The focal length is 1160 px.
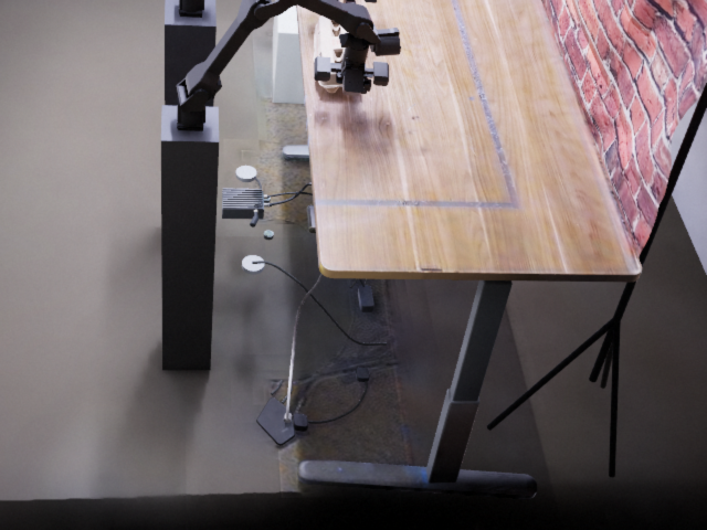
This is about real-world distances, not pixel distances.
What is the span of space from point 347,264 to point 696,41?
2.965ft

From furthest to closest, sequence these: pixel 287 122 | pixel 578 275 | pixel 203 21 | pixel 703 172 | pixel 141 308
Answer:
pixel 287 122
pixel 703 172
pixel 141 308
pixel 203 21
pixel 578 275

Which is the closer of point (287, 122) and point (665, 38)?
point (665, 38)

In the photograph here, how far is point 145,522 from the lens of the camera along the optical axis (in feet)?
10.006

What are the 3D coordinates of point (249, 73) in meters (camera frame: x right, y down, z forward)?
(-0.405, -0.743, 4.509)

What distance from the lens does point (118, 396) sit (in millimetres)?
3332

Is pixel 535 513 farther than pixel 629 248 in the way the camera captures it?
Yes

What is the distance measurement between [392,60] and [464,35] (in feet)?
0.846

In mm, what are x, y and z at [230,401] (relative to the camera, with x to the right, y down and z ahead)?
(-356, 395, 3365)

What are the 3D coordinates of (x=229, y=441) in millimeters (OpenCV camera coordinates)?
(-349, 495, 3265)

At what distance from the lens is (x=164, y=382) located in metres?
3.387

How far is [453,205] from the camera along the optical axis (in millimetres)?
2758

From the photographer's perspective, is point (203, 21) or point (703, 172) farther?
point (703, 172)

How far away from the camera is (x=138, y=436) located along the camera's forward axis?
10.635ft

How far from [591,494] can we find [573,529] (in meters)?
0.137

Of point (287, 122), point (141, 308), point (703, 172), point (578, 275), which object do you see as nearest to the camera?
point (578, 275)

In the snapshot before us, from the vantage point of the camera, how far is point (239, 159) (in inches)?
162.85

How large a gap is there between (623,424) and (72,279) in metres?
1.746

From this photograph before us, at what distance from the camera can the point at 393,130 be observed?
2938 millimetres

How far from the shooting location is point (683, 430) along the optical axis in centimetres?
347.7

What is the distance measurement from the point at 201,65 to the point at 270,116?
156.3cm

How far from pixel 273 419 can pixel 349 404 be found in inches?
9.20

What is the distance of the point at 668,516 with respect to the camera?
127.95 inches
